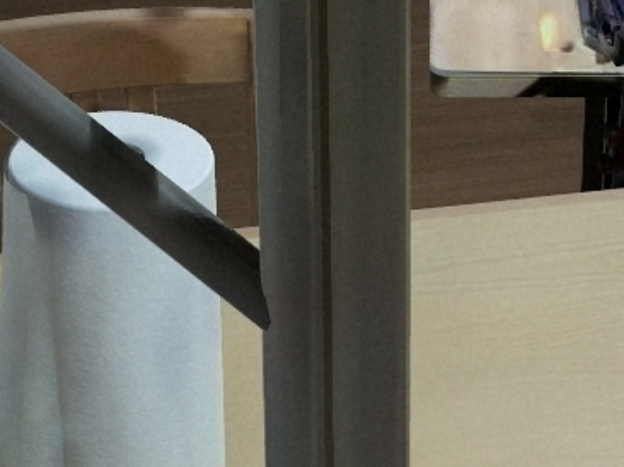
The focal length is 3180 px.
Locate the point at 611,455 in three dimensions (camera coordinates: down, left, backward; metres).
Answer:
(0.157, -0.212, -2.243)

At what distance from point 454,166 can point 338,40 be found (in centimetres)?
336.0

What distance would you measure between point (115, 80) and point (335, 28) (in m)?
1.762

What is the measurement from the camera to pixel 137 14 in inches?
104.13

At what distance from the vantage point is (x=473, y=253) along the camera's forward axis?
2.500 m

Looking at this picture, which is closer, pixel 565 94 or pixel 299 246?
pixel 299 246

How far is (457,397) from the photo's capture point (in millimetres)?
2313

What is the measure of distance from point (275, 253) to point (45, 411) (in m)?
1.123

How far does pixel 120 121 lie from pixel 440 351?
1.336 ft

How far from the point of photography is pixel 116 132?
2054mm

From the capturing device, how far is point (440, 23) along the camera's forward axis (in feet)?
9.530

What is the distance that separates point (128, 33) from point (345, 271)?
171.8 centimetres

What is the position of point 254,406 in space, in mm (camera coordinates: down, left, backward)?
(126, 41, -2306)

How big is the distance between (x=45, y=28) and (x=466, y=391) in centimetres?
53.2

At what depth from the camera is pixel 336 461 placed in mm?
972

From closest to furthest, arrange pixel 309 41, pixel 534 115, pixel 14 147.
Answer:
pixel 309 41 < pixel 14 147 < pixel 534 115

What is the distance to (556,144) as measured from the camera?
4312mm

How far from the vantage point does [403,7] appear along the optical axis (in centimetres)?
91.5

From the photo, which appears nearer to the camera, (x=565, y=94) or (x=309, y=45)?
(x=309, y=45)

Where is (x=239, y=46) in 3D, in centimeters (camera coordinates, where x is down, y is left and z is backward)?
(-15.6, 6.0, -266.0)

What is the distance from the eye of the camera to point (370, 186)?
935mm

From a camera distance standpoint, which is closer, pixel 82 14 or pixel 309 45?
pixel 309 45

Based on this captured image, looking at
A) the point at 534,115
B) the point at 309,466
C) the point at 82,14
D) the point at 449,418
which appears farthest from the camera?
the point at 534,115
